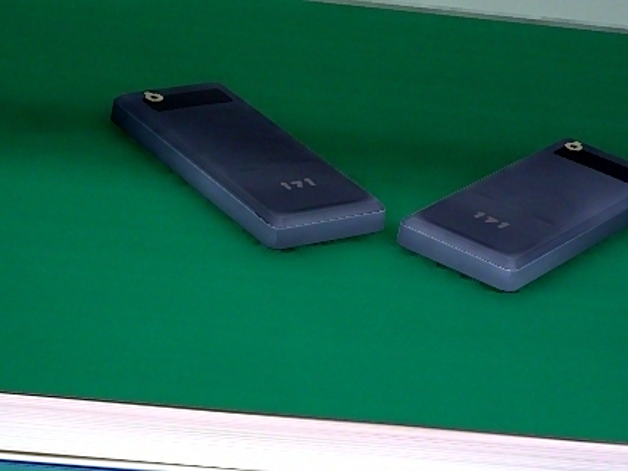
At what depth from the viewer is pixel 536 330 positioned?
773 millimetres

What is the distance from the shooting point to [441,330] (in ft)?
2.509

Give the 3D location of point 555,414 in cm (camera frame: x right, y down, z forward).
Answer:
(7.4, 5.5, 72.6)

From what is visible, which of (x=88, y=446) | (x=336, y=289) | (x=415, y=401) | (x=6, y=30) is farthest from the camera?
(x=6, y=30)

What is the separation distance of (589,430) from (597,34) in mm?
345

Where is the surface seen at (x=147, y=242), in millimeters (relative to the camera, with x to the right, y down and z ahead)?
(-56, 2, 793)

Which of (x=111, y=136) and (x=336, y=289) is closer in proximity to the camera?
(x=336, y=289)

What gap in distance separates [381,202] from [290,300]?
0.293 feet

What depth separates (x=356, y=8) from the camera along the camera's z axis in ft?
3.342

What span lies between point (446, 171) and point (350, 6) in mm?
164

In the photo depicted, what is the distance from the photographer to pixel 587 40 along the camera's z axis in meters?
1.021

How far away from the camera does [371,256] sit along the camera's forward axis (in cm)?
80.6

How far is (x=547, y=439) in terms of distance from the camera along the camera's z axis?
27.73 inches

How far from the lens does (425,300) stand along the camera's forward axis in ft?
2.565

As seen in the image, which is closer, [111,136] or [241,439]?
[241,439]

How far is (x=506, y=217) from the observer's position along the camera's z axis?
0.820 m

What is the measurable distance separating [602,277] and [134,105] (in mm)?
183

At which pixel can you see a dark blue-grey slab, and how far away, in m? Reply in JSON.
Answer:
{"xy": [525, 212], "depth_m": 0.825}
